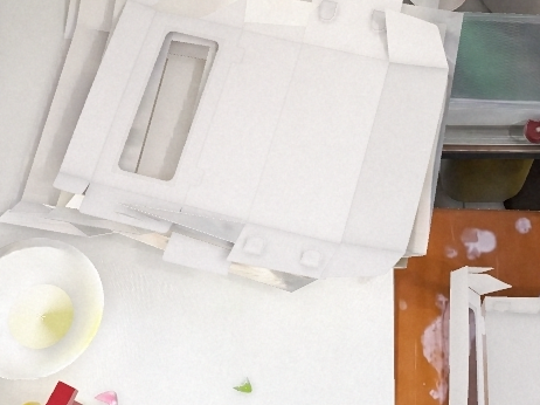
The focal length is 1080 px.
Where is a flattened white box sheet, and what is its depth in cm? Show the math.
Pixel: (343, 196)
Endpoints: (92, 85), (427, 164)
Apparent size = sqrt((427 - 92)**2 + (164 - 85)**2) = 344 px
Physical size ~ 43.9 cm
Depth = focal length * physical size / apparent size = 1080 * 43.9 / 344 = 137.8 cm
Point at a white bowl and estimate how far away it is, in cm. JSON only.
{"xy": [22, 335], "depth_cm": 132.6}
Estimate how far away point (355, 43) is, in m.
1.414
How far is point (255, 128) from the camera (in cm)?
137.1
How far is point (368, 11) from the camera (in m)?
1.414
